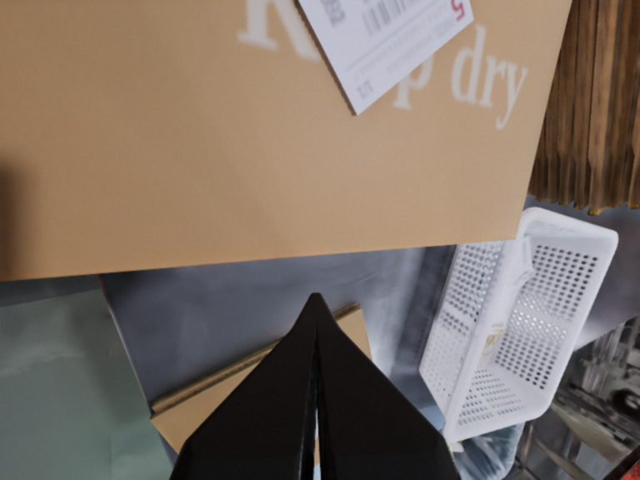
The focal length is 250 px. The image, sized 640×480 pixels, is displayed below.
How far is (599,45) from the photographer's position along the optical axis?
0.599 feet

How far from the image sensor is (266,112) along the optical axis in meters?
0.092

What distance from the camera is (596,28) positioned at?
0.602 feet

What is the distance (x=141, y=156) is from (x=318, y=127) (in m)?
0.063

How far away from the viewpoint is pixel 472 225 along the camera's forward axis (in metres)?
0.155

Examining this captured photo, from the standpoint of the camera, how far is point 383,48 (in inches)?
4.01

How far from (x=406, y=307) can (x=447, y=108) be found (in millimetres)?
399

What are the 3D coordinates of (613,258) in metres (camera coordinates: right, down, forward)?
(0.863, 0.055, 0.736)

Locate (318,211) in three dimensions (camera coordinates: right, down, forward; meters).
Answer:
(-0.001, -0.013, 0.110)

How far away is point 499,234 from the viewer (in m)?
0.169

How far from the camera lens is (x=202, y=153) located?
8.7cm

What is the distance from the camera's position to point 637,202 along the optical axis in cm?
20.3

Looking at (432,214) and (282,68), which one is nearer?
(282,68)

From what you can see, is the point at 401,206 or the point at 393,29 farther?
the point at 401,206

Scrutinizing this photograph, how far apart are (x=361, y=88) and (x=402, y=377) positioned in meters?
0.552

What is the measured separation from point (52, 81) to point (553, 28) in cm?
23.1

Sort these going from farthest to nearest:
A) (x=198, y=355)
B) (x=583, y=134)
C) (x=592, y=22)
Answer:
(x=198, y=355), (x=583, y=134), (x=592, y=22)

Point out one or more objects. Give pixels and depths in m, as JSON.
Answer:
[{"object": "white plastic basket", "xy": [562, 232], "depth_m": 0.458}, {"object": "flat brown mailer box", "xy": [242, 364], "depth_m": 0.346}]
